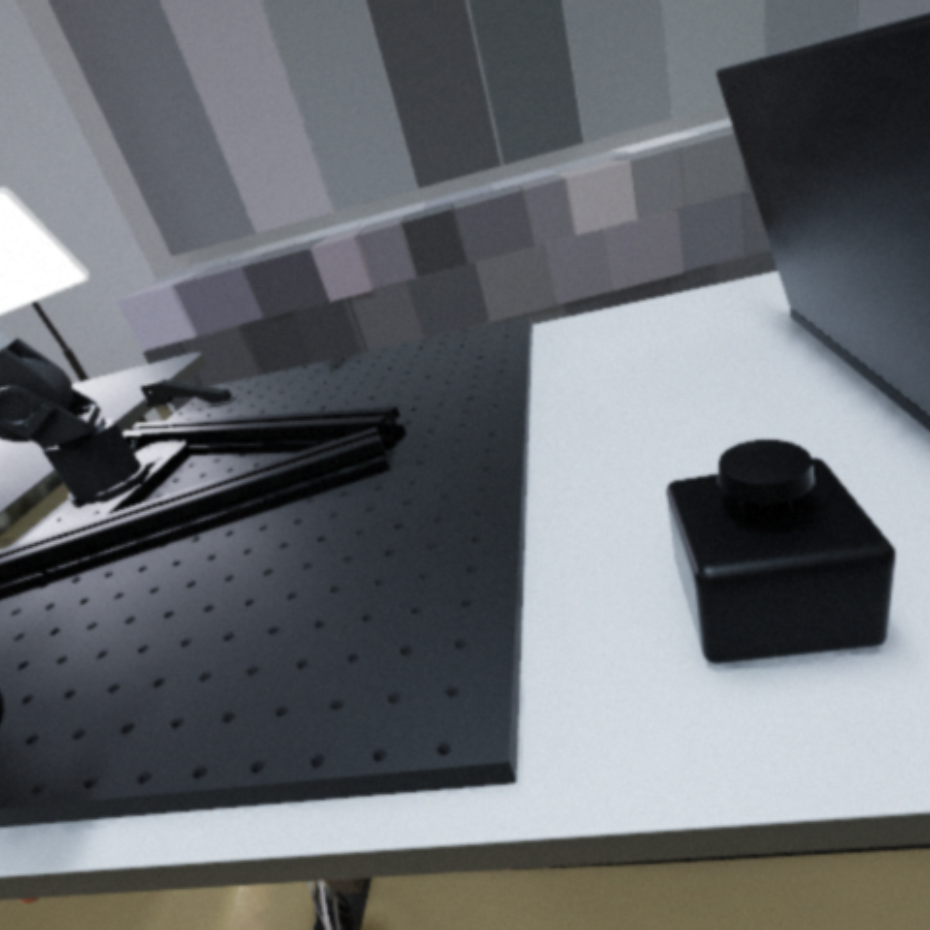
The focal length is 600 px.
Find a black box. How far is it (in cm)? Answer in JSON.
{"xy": [768, 502], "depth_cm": 25.5}
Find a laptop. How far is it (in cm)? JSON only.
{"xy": [911, 235], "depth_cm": 31.1}
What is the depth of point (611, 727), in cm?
26.6
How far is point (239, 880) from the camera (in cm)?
26.5
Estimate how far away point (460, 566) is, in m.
0.369
